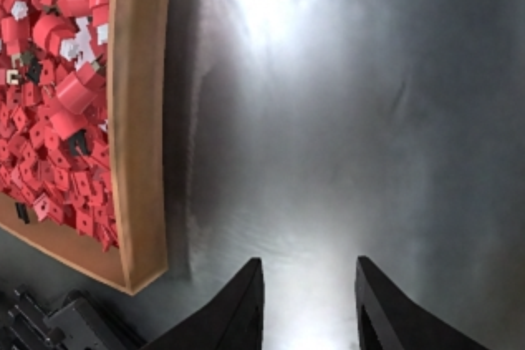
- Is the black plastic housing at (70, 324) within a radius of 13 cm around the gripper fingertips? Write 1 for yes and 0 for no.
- 0
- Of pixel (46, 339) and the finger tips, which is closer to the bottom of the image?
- pixel (46, 339)
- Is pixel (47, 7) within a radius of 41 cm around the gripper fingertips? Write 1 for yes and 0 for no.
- 1
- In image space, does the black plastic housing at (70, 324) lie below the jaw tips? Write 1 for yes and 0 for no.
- 1
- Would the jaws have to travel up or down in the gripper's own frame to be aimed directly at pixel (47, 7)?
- up
